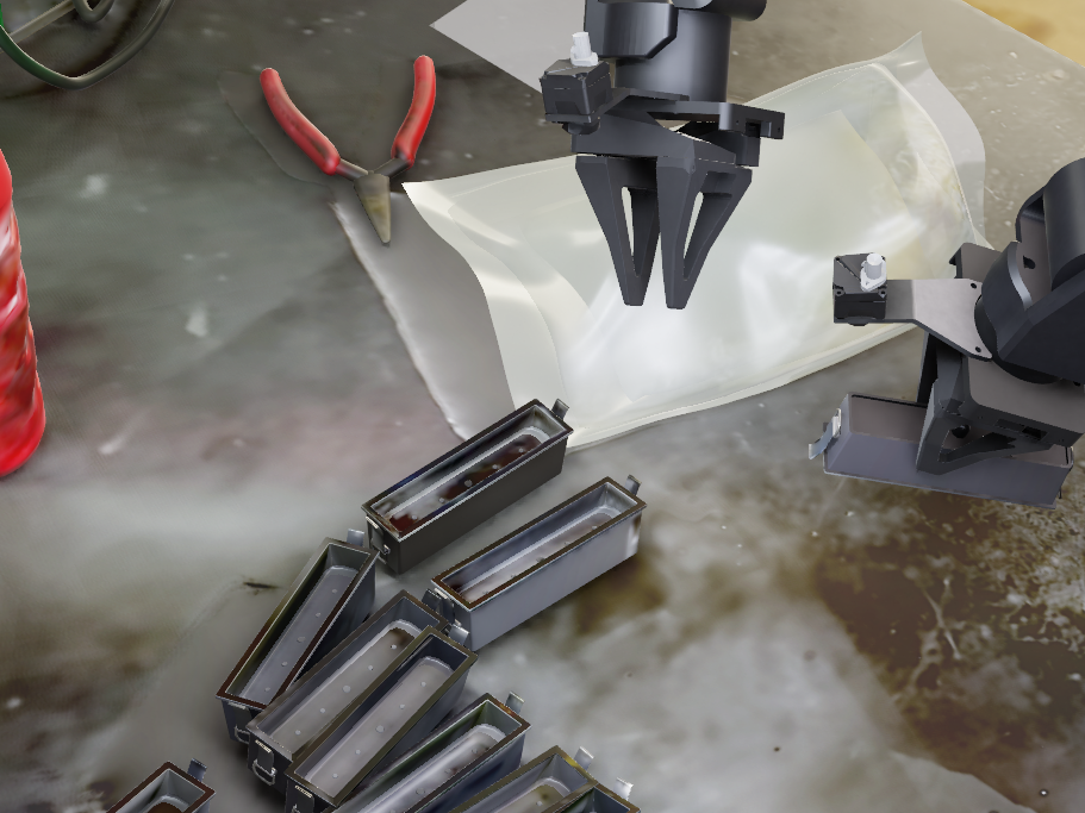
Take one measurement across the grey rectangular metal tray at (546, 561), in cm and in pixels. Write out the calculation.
Real size ≈ 4.4 cm
Endpoints: (524, 525), (566, 594)
Apparent size = √((566 - 524)² + (594 - 525)²) = 81 px
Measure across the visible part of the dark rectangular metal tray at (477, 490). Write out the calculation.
Real size ≈ 4.5 cm
Endpoints: (451, 449), (493, 515)
Apparent size = √((493 - 451)² + (515 - 449)²) = 78 px
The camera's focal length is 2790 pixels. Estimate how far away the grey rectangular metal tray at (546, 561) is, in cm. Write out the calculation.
Depth = focal length · real size / apparent size = 2790 · 4.4 / 81 = 151.6 cm
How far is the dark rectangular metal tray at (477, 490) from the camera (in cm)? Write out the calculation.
Depth = focal length · real size / apparent size = 2790 · 4.5 / 78 = 161.0 cm
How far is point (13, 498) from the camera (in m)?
1.541
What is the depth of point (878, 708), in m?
1.470
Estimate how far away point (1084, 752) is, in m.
1.457
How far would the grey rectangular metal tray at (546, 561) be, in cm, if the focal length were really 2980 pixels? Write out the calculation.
Depth = focal length · real size / apparent size = 2980 · 4.4 / 81 = 161.9 cm
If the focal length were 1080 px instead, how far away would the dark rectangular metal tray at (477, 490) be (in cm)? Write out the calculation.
Depth = focal length · real size / apparent size = 1080 · 4.5 / 78 = 62.3 cm
